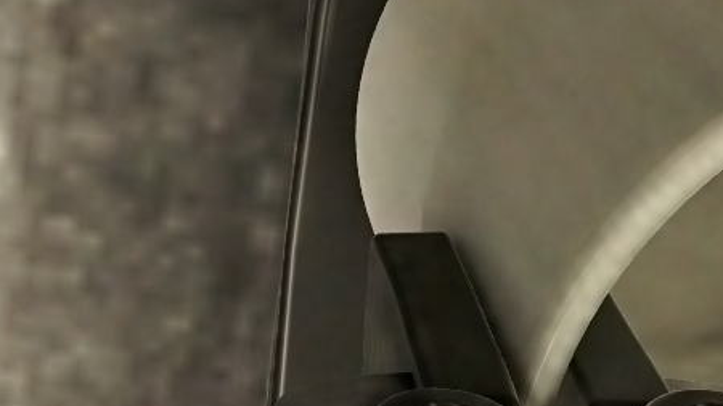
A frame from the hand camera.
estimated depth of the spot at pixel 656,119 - 0.143 meters
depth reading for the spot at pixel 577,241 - 0.141 meters
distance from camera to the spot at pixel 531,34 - 0.176 meters
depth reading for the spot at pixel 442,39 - 0.197 meters
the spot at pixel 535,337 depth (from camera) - 0.141 meters
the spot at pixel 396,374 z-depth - 0.146 meters
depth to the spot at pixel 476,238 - 0.163 meters
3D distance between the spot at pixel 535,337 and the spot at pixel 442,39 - 0.063 meters
